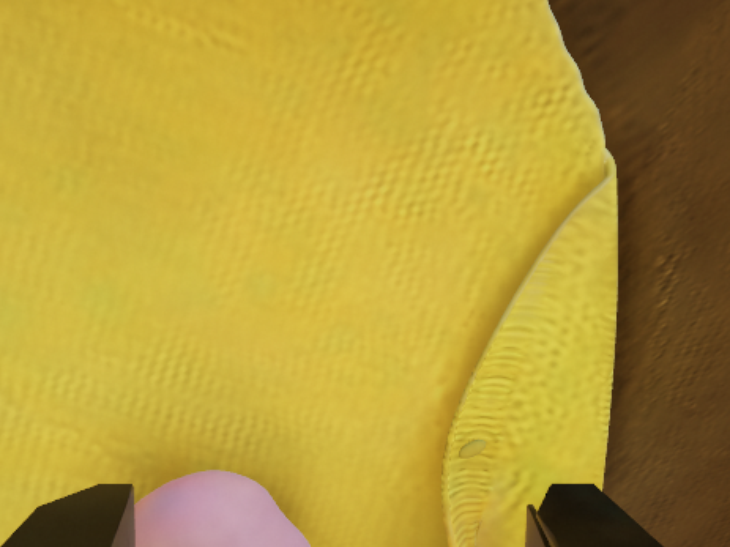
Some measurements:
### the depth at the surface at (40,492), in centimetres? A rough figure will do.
about 20 centimeters

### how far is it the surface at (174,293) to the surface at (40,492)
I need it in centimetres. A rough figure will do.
about 5 centimeters

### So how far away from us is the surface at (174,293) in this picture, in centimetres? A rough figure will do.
about 19 centimeters

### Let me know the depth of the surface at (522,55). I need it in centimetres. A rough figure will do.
about 18 centimeters

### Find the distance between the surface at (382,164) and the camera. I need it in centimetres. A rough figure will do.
about 19 centimeters

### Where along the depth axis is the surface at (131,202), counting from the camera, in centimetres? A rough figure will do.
about 19 centimeters

